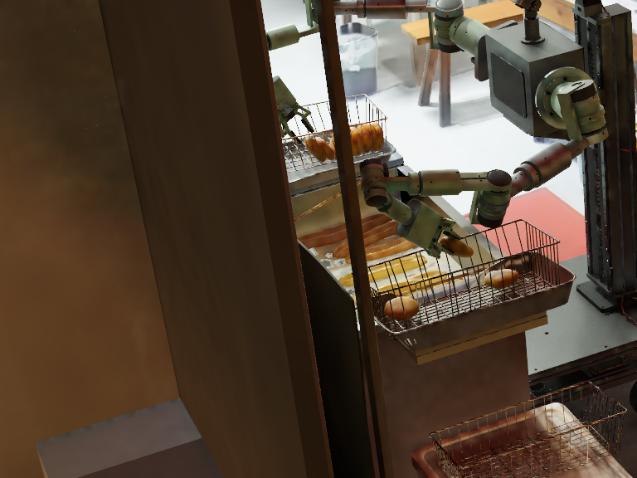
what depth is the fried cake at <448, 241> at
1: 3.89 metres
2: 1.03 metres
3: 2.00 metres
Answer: 1: 3.89 metres
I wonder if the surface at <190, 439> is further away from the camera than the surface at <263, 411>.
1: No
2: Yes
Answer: 2: Yes
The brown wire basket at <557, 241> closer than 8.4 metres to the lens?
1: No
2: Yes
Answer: 2: Yes
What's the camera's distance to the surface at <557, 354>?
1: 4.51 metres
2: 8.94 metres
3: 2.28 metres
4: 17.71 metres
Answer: 1: 4.51 metres
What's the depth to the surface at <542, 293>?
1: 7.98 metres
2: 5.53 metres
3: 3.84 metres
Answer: 3: 3.84 metres
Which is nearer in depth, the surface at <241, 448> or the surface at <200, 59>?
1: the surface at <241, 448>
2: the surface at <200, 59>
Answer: 2: the surface at <200, 59>
